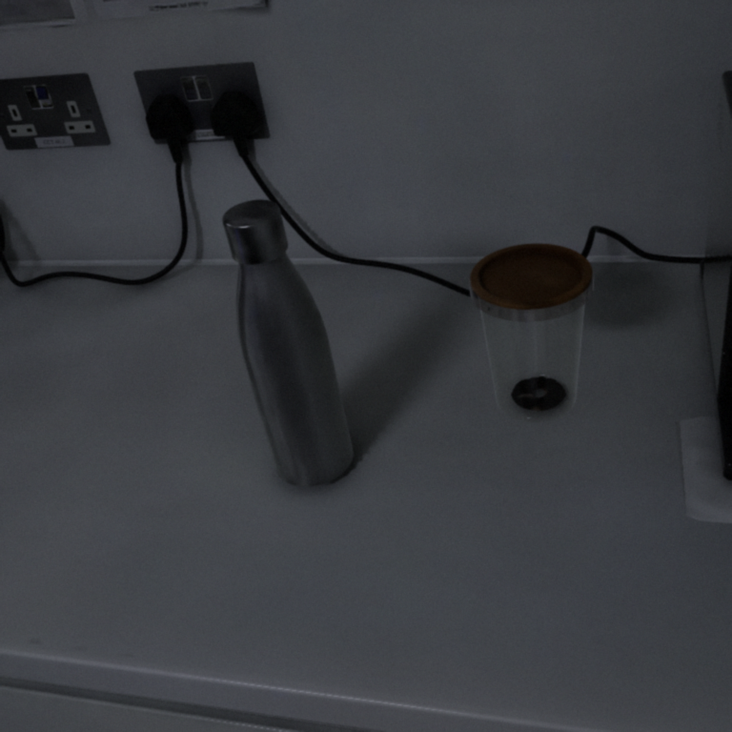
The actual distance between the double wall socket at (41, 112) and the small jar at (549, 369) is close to 691mm.
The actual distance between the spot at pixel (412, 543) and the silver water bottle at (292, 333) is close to 191mm.
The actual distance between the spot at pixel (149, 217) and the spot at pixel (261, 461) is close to 447mm.
